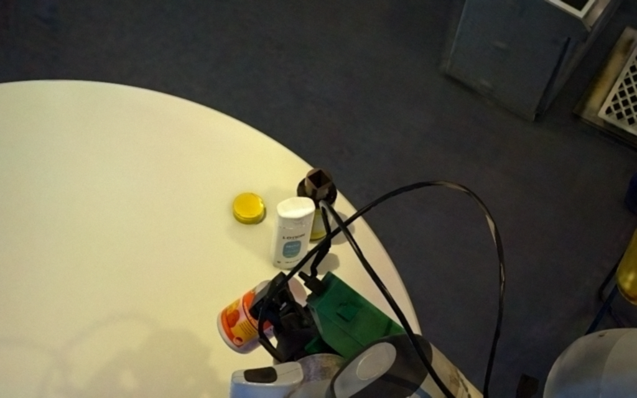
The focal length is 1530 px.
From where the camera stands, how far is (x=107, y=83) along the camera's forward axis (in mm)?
2057

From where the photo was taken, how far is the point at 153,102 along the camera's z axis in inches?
80.54

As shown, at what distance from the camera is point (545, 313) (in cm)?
318.0

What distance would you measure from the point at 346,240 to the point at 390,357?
60.7 cm

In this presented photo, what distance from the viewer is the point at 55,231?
191.6 centimetres

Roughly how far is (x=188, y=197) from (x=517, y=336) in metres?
1.339

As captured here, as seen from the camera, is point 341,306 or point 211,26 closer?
point 341,306

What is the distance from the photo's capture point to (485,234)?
10.751ft

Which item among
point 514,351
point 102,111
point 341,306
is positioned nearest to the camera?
point 341,306

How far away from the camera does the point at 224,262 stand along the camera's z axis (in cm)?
191.5

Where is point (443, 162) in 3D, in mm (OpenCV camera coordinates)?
(277, -80, 3374)

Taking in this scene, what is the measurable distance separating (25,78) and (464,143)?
98.5 centimetres

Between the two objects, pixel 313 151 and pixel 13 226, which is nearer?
pixel 13 226

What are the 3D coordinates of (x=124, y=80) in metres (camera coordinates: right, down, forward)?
(-0.433, -0.264, 3.406)

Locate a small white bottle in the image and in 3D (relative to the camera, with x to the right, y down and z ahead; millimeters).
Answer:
(287, 244), at (-38, 56, 1870)

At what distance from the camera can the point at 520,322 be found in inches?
124.41

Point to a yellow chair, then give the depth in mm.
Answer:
[629, 284], 2358 mm

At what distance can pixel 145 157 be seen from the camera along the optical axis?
1.994m

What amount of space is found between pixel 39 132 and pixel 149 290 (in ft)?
0.918
